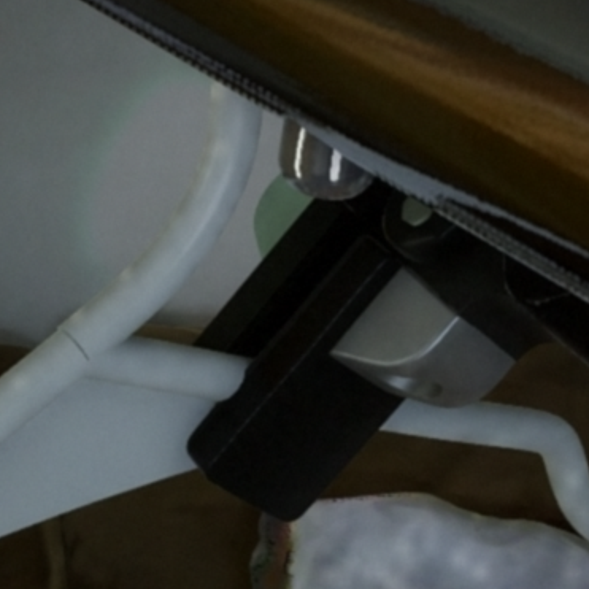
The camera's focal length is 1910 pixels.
Q1. What's the z-distance of the white coat hanger near 73,423 from the camera?
(A) 139 millimeters
(B) 240 millimeters
A1. B

Q2. Estimate how far from the lens pixel 35,375 is.
(A) 120 millimeters
(B) 232 millimeters
A2. B

Q3. Quick one: pixel 226,254 or pixel 399,429, which is farther out from the camera?
(A) pixel 226,254
(B) pixel 399,429
A3. A

Q4. How far away from the viewer does pixel 523,121 sit?
(A) 134 millimeters
(B) 18 millimeters
(C) 35 millimeters
(D) 69 millimeters
A4. A

Q5. At what distance from the camera does pixel 545,431 appear?
(A) 493 millimeters
(B) 295 millimeters
A5. B

Q6. Tell me the distance between pixel 35,375 and the white coat hanger near 73,423.
A6. 11 millimeters.

Q7. Next, the distance between pixel 226,254 and pixel 402,540.
(A) 1795 millimeters
(B) 845 millimeters
(C) 187 millimeters
(D) 397 millimeters
A7. D

Q8. How much distance lies between pixel 545,431 and pixel 543,353, point to point?
(A) 734 millimeters
(B) 1421 millimeters
(C) 379 millimeters
(D) 2752 millimeters
A8. B

